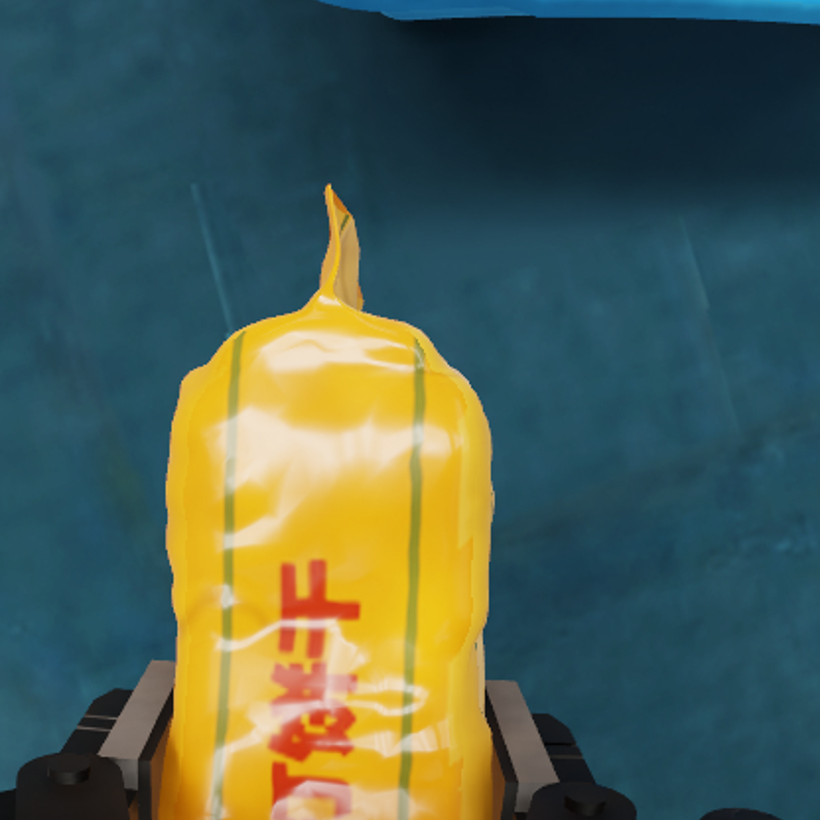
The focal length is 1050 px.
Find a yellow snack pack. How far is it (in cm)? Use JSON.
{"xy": [290, 736], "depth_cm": 12.3}
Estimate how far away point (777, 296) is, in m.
0.309
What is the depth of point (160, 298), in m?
0.312
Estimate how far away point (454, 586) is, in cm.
12.3
